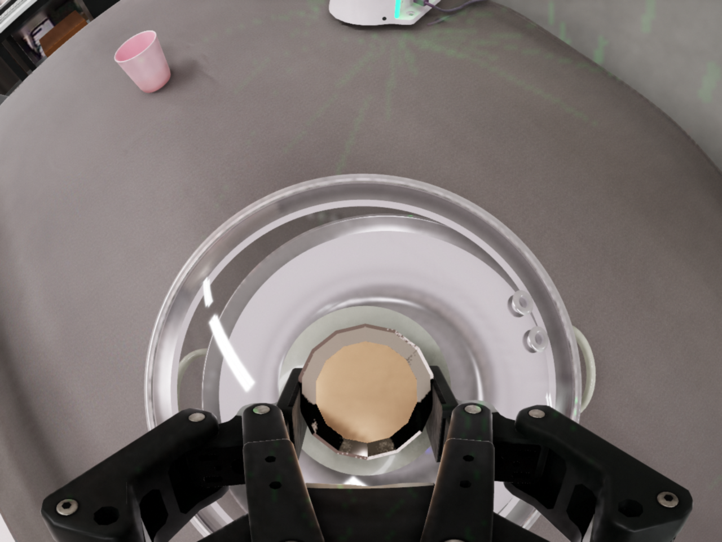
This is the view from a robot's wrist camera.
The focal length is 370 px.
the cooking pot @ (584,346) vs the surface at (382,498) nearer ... the surface at (382,498)
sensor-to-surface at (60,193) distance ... 44.5 centimeters
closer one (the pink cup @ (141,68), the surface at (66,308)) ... the surface at (66,308)
